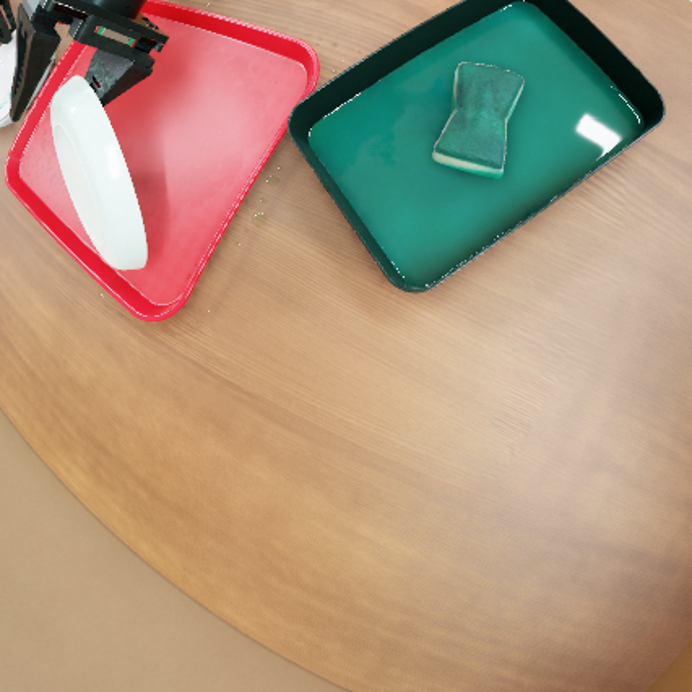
The plate at 96,161 is at a depth of 26 centimeters.
As far as I can tell, the green sponge at 471,138 is 29 centimeters from the camera.
Measured from the camera, the dark tray at 376,122 is 33 centimeters away.
Pixel 358,436 has a depth from the camera of 35 centimeters.
As far as I can tell, pixel 171,208 is 39 centimeters from the camera.
When pixel 286,171 and pixel 590,276 are compared by distance to the camera, the closer is pixel 590,276.
The estimated depth of pixel 299,481 from the camera is 37 centimeters.
The scene depth at pixel 119,679 is 27 centimeters.
